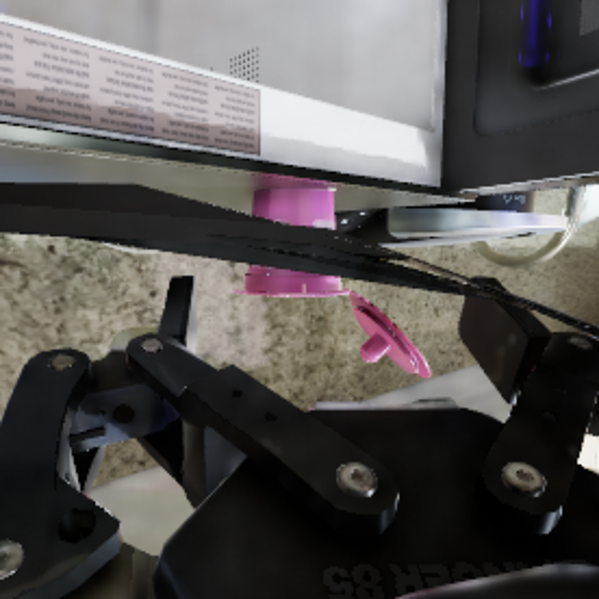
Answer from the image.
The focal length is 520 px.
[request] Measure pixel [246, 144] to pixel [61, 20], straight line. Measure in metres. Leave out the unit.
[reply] 0.333
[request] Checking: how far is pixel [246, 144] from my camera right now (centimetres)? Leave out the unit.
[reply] 18.5
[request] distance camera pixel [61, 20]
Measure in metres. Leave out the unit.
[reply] 0.410
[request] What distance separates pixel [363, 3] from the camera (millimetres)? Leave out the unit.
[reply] 303
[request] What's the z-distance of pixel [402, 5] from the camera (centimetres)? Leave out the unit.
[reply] 28.5
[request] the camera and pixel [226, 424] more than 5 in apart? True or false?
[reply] false
